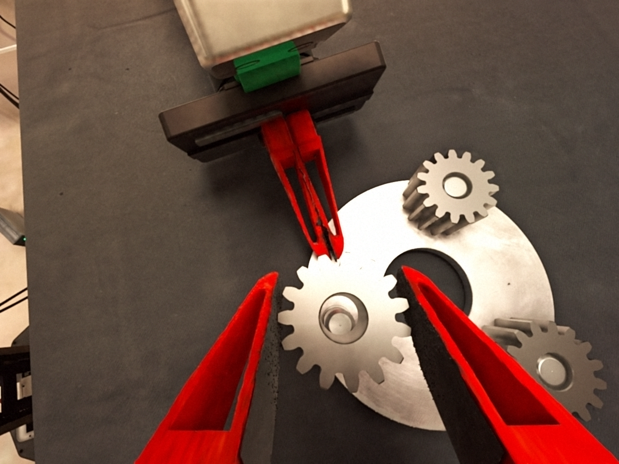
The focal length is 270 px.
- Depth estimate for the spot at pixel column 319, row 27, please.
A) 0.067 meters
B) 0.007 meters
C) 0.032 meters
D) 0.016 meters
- A) 0.067 meters
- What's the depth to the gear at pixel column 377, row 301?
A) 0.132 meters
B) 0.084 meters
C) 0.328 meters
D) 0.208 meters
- B) 0.084 meters
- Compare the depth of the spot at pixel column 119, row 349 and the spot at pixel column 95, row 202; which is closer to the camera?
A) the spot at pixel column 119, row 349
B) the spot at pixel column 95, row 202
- A) the spot at pixel column 119, row 349
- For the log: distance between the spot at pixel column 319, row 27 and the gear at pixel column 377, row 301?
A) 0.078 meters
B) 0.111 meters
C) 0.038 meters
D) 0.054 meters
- A) 0.078 meters
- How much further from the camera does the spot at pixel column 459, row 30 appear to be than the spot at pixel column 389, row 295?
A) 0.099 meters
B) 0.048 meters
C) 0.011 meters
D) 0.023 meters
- B) 0.048 meters
